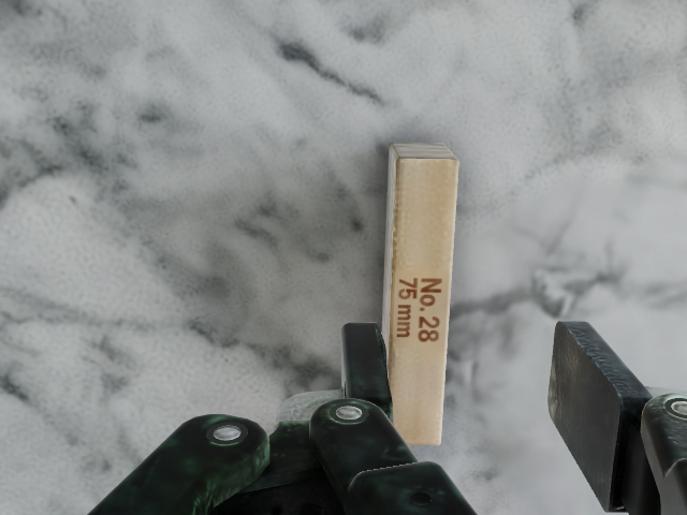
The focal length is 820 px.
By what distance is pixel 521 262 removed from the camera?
224mm

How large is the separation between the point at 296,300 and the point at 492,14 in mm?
91

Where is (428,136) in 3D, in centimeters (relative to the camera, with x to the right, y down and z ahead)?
(2.2, -3.1, 21.3)

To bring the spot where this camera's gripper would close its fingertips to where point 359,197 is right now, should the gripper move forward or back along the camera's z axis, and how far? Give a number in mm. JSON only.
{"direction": "forward", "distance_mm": 45}

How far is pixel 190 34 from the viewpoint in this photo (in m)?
0.204

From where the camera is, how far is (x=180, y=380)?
232 mm

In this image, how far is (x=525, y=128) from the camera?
213mm

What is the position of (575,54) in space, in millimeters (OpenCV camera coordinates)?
(59, -51, 208)

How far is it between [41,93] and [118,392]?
0.280 feet

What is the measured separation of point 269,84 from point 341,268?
0.174 feet

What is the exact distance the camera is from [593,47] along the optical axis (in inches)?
8.17

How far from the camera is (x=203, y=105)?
0.687ft

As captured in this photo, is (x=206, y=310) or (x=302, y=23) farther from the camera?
(x=206, y=310)

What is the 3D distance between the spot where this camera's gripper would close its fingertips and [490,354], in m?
0.062

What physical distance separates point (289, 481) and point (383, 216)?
0.113 meters

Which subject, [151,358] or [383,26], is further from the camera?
[151,358]

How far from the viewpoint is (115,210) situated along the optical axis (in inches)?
8.55

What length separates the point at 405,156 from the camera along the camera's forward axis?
19.2 cm

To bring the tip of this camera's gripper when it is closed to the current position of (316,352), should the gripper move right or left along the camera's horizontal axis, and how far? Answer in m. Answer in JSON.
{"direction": "left", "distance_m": 0.032}

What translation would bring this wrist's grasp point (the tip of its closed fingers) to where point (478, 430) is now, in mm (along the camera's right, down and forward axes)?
(15, 29, 66)

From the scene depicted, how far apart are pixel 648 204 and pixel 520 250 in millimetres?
36

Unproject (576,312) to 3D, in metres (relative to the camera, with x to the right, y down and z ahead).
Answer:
(0.065, 0.015, 0.228)

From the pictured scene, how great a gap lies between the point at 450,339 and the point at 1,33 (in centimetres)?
14.3

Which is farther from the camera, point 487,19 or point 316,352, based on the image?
point 316,352

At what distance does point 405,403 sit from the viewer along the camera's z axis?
0.680 feet
